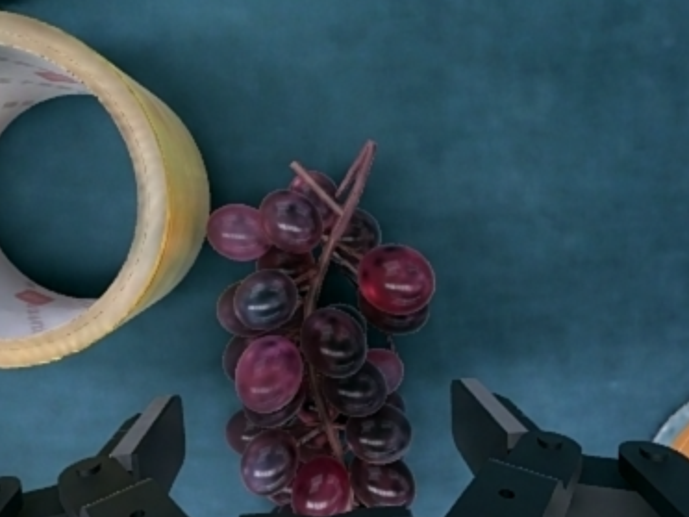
Please tell me the depth of the red grapes at <388, 288> as seen from the camera.
about 121 mm
Can you estimate how far the spot at pixel <310, 208> is from the red grapes at <388, 288>?
about 33 mm
Please tell me the depth of the spot at pixel <189, 154> as seen from the camera.
about 143 mm
Give an estimate of the distance between the spot at pixel <415, 201> and the spot at pixel <647, 464>.
about 105 mm
